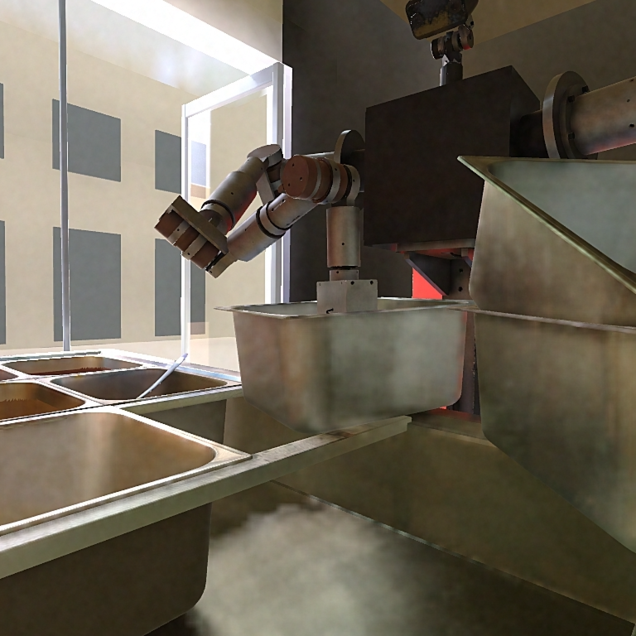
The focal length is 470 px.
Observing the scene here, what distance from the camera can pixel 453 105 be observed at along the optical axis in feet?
2.720

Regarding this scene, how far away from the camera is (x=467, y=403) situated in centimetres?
112.2

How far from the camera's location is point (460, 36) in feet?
2.943

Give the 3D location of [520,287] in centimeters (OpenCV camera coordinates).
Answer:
(17.5, -2.6, 40.5)

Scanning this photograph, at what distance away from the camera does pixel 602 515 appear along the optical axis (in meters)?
0.312

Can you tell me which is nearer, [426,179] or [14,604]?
[14,604]

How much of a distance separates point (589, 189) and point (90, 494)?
0.729 meters

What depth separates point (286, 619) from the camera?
46.4 centimetres

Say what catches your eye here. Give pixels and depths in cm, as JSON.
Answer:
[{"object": "steel food tray", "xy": [97, 384], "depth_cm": 98.1}]

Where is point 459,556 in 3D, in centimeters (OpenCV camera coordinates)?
(17.5, 29.6, 58.1)

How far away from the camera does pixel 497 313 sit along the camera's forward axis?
0.417 metres

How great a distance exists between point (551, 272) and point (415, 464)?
361mm

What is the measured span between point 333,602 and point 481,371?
287 millimetres

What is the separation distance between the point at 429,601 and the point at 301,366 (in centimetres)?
28.2

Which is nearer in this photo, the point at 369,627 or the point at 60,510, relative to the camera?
the point at 60,510

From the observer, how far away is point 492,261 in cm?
45.8

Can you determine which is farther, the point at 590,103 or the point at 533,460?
the point at 590,103

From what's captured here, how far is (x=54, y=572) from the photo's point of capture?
1.139 feet
